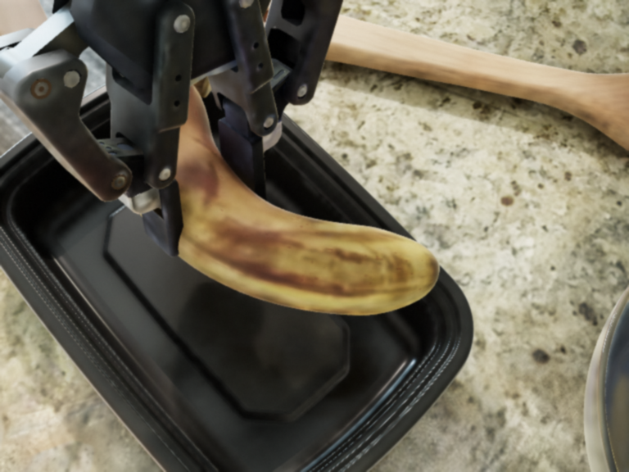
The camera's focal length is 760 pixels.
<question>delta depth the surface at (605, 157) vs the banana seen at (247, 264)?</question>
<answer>14.7 cm</answer>
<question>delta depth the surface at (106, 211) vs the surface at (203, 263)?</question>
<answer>10.5 cm</answer>
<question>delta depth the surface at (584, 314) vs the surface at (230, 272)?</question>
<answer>10.1 cm</answer>
